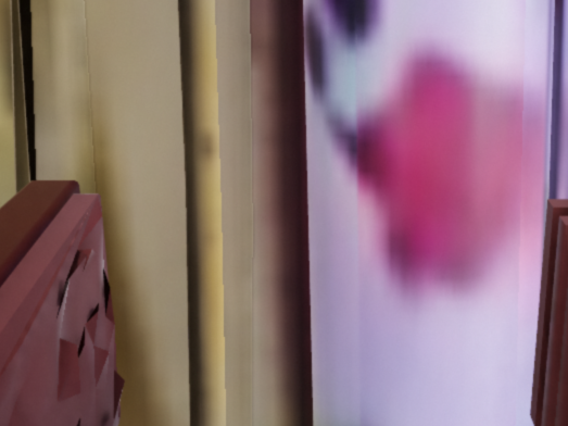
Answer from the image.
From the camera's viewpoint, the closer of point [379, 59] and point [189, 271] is point [379, 59].
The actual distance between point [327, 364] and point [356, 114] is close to 2.9 cm.
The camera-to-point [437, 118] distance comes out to 9.4 cm.
